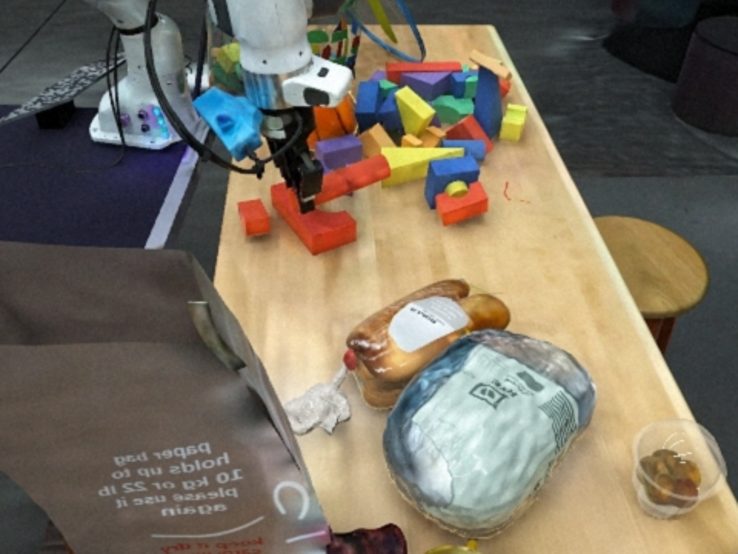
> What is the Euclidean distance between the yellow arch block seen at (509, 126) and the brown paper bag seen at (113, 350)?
About 97.7 centimetres, straight-line.
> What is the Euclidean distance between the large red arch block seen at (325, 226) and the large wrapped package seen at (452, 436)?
About 45.3 centimetres, straight-line.
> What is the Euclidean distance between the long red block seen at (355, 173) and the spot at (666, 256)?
About 90.1 centimetres, straight-line.
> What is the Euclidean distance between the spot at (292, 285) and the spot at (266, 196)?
About 22.6 centimetres, straight-line.
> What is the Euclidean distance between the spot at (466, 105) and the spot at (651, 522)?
About 84.6 centimetres, straight-line.
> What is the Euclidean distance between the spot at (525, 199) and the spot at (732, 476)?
About 125.9 centimetres, straight-line.
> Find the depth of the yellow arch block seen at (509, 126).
129.6 centimetres.
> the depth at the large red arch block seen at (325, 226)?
The depth is 104.6 centimetres.
